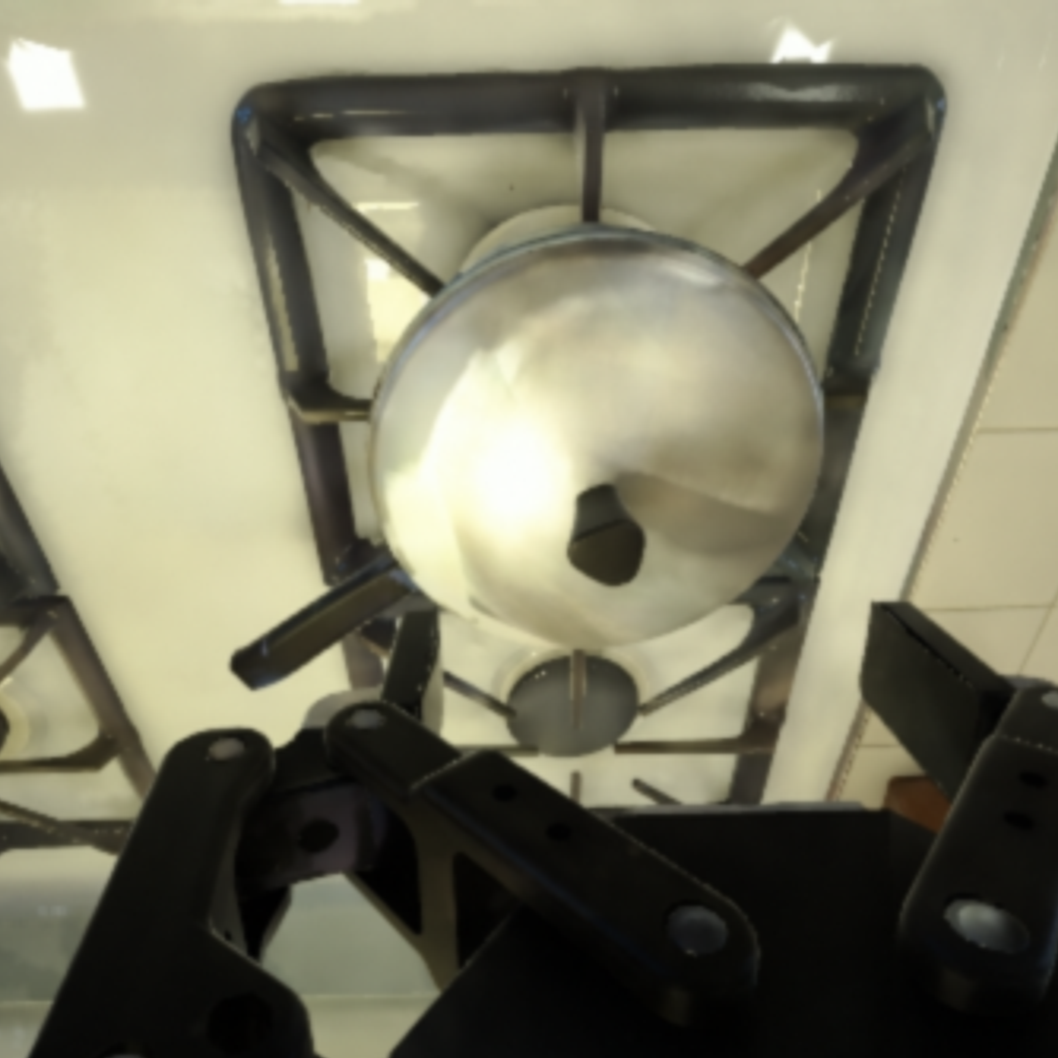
Side to side, the width of the silver lid is about 15.4 cm.
